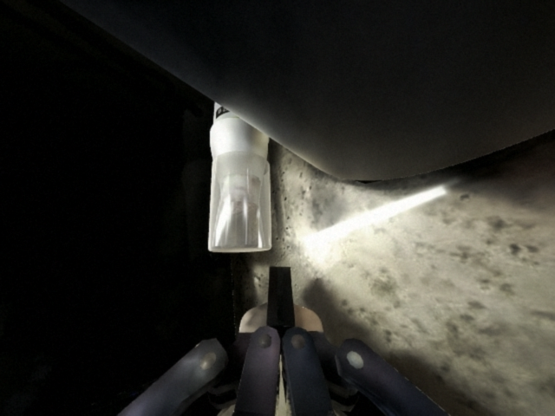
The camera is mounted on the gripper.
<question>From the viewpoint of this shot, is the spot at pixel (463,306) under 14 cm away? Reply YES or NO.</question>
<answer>YES.</answer>
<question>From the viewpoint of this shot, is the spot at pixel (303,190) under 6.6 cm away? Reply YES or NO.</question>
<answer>NO.</answer>
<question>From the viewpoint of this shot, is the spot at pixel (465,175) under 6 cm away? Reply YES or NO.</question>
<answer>NO.</answer>
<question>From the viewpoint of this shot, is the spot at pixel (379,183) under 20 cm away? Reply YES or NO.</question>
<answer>YES.</answer>
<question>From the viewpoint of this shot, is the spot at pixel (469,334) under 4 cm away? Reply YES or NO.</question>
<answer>NO.</answer>
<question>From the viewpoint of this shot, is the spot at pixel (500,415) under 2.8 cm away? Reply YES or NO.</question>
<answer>NO.</answer>
